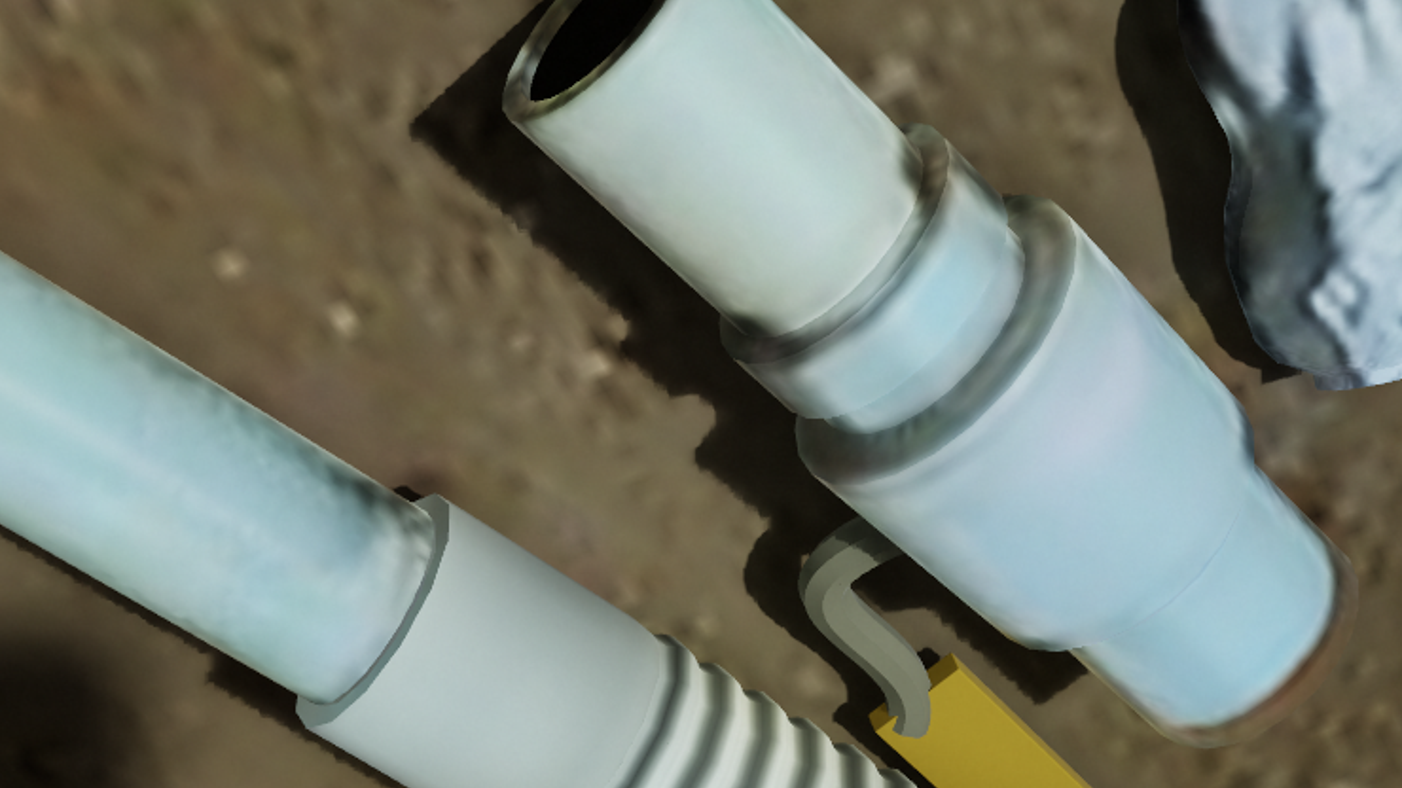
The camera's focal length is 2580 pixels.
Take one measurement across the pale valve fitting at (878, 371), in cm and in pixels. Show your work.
True size ≈ 12.9 cm
Opposite edges: (547, 9), (1221, 746)
Size in pixels = sqrt((1221 - 547)^2 + (746 - 9)^2) = 999 px
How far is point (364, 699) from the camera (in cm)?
32.3
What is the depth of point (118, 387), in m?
0.31
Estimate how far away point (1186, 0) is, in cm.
29.6
